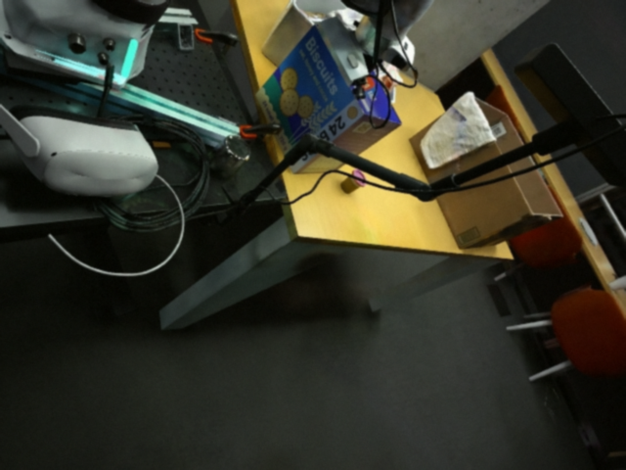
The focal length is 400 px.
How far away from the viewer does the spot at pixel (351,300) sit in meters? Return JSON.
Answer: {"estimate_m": 2.08}
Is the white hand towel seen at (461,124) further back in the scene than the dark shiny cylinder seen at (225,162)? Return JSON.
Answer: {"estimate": true}
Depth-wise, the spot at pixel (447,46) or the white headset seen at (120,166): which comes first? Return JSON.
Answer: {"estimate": "white headset seen at (120,166)"}
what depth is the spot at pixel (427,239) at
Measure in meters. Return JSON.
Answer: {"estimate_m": 1.28}
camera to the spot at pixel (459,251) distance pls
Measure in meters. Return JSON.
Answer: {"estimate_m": 1.40}
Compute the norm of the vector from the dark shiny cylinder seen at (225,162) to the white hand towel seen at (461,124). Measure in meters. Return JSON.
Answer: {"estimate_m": 0.93}
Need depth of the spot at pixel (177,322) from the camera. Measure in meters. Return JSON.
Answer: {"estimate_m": 1.32}
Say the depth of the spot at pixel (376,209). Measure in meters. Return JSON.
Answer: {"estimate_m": 1.15}
